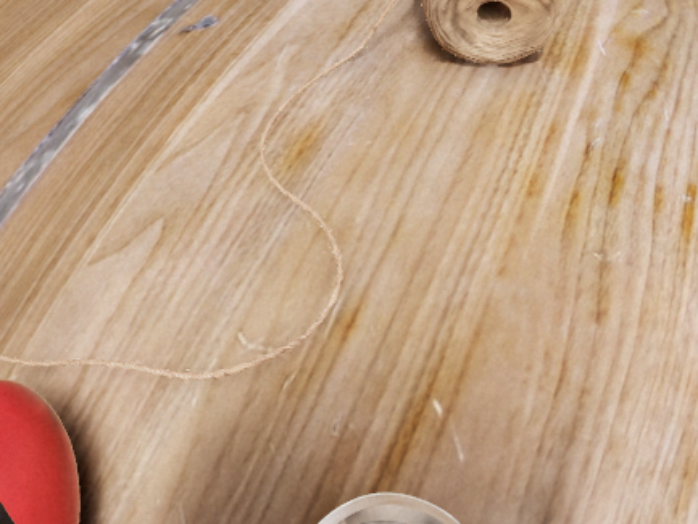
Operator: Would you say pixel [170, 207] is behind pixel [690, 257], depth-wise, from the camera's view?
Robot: Yes.
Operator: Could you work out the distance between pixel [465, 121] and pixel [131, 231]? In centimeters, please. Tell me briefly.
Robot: Pixel [465, 121] and pixel [131, 231] are 16.1 centimeters apart.
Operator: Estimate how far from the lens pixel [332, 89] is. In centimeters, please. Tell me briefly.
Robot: The camera is separated from pixel [332, 89] by 29.2 centimeters.
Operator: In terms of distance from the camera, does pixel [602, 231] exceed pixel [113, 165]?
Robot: No.
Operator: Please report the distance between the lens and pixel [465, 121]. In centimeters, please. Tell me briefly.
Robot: The range from the camera to pixel [465, 121] is 27.1 centimeters.
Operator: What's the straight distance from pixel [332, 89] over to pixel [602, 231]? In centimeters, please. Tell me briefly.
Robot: Pixel [332, 89] and pixel [602, 231] sit about 14.8 centimeters from each other.
